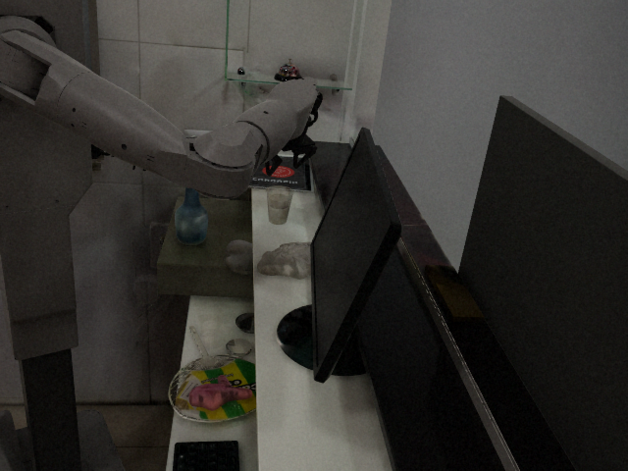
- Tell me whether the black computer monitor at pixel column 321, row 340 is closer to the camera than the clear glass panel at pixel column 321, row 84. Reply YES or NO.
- YES
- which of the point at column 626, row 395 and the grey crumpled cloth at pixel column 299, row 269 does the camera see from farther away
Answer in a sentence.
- The grey crumpled cloth at pixel column 299, row 269 lies farther out.
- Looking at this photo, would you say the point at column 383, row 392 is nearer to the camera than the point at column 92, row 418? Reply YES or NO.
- YES
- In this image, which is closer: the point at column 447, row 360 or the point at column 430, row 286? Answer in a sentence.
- The point at column 447, row 360 is closer.
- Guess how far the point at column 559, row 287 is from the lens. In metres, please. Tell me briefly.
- About 0.942 m from the camera.
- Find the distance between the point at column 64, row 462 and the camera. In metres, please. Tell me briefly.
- 1.803 m, roughly.
